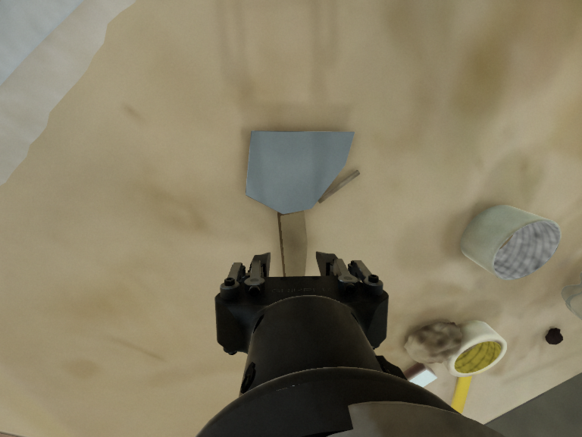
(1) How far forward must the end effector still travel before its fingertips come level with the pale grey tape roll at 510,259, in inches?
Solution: 1.6 inches
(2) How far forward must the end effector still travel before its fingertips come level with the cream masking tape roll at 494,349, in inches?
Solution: 3.7 inches
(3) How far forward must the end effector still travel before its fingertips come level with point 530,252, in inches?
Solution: 1.2 inches
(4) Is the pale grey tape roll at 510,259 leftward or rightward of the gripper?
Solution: right
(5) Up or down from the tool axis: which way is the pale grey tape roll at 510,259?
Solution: down
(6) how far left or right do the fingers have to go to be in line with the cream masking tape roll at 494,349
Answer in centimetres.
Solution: 33.9 centimetres to the right
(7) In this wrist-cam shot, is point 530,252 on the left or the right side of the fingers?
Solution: right
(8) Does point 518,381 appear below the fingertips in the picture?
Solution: yes
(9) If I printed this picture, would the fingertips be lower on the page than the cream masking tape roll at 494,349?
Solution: no
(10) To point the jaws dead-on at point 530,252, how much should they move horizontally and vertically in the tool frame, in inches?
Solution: 11.8 inches to the right, 0.4 inches down
